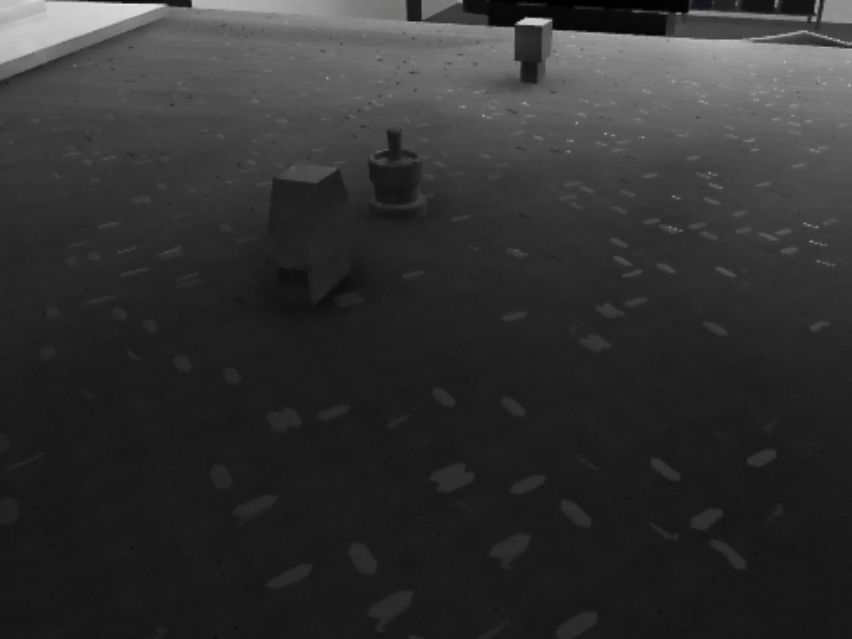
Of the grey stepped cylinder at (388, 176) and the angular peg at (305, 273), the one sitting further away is the grey stepped cylinder.
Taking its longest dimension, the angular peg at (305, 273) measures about twenty-nine millimetres.
